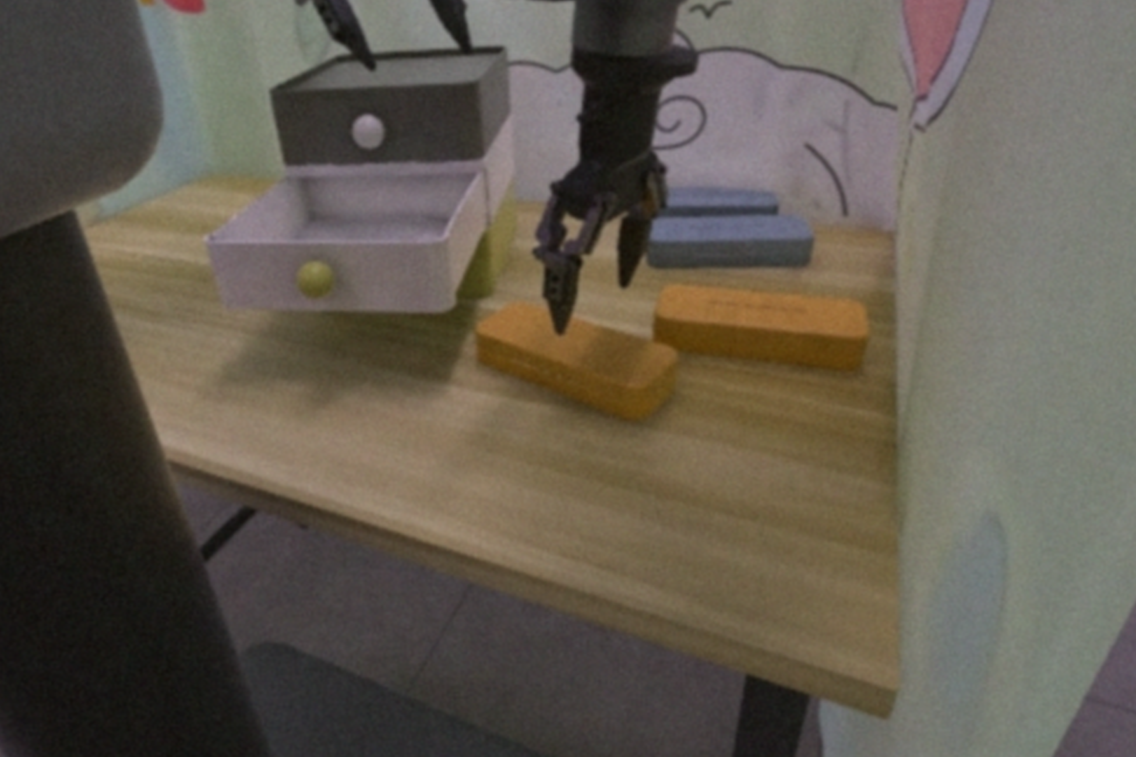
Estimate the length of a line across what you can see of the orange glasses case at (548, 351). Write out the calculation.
Physical size ≈ 16.9 cm
Edges: (474, 329), (672, 390)
Size in the image = √((672 − 474)² + (390 − 329)²) = 207 px
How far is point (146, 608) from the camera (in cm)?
36.3
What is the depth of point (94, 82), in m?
0.249
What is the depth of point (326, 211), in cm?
75.7
